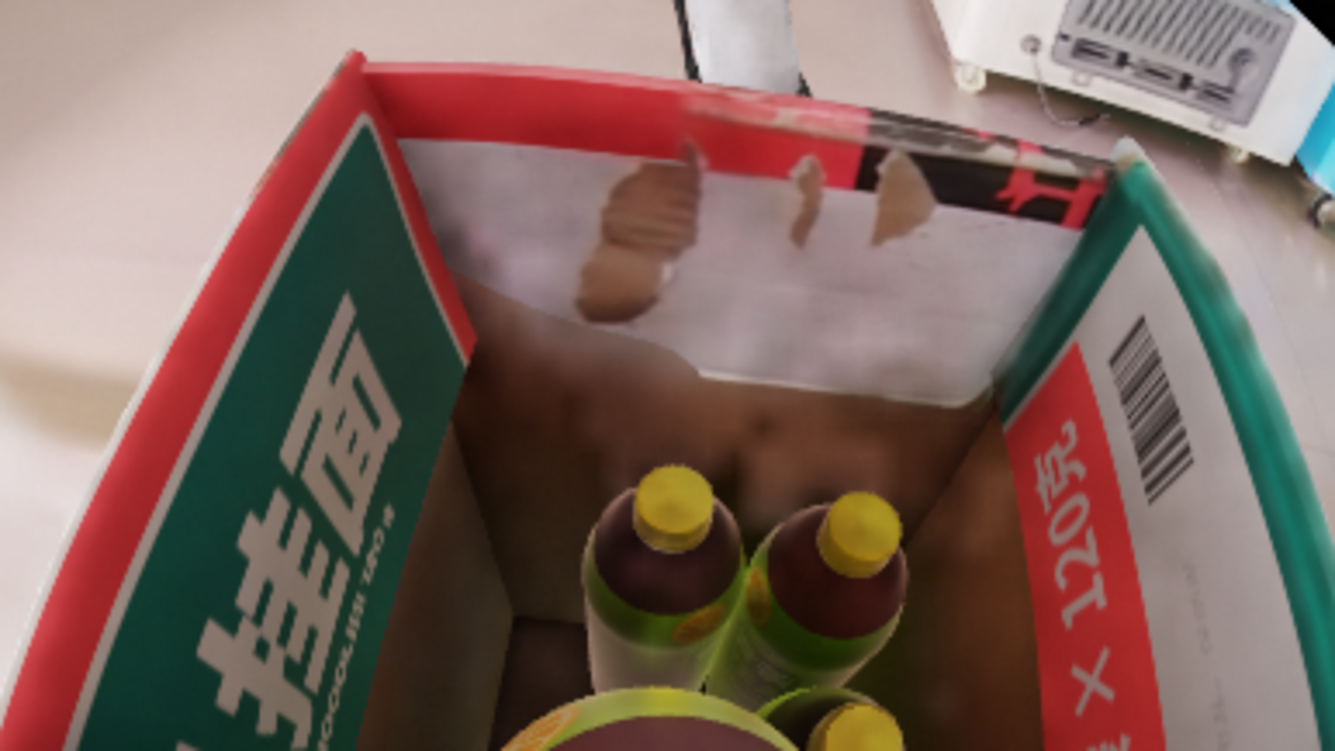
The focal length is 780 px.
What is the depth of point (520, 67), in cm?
19.0
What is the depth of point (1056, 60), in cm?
79.7
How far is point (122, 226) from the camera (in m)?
0.818
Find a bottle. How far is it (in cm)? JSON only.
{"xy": [672, 621], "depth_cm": 31.2}
